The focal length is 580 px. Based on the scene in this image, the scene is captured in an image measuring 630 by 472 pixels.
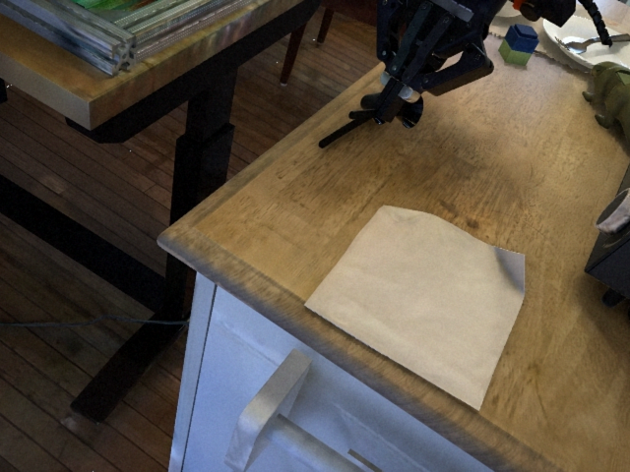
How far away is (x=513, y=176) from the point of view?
24.01 inches

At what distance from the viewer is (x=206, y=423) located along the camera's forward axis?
66.0 centimetres

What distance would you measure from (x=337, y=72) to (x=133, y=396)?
164.0 cm

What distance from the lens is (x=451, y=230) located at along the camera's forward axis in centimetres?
52.2

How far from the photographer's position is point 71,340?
4.423ft

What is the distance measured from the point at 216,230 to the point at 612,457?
0.334 m

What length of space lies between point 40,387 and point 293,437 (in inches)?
39.44

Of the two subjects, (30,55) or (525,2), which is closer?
(525,2)

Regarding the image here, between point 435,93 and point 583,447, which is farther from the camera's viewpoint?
point 435,93

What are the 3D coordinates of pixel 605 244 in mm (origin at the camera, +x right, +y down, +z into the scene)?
(250, 7, 496)

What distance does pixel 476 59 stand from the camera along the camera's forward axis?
48.2cm

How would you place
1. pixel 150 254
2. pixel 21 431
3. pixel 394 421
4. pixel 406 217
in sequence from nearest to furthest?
pixel 394 421, pixel 406 217, pixel 21 431, pixel 150 254

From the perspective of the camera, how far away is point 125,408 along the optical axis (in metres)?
1.271

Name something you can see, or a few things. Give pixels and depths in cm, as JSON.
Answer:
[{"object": "green toy animal", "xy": [620, 99], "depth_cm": 70.6}, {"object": "blue toy brick", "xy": [521, 43], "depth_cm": 77.0}, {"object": "paper sheet", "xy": [431, 300], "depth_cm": 46.0}]

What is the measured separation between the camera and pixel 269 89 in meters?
2.235

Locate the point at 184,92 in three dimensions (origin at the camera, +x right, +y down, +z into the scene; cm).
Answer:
(-17.6, -19.3, 77.7)

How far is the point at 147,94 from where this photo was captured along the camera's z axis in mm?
688

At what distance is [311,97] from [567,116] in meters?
1.622
